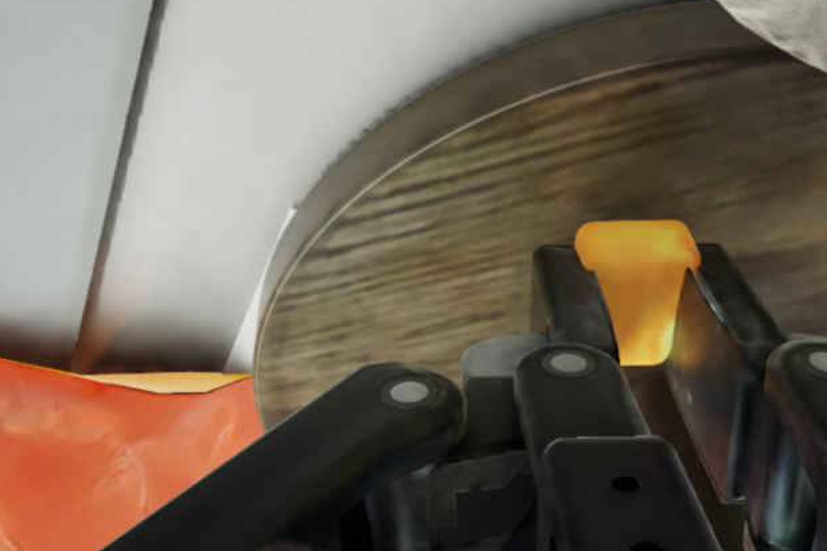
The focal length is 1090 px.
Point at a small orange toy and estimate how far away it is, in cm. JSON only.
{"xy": [634, 268], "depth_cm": 15.2}
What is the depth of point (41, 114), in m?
0.175
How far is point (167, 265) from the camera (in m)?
0.211
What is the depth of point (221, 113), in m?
0.184
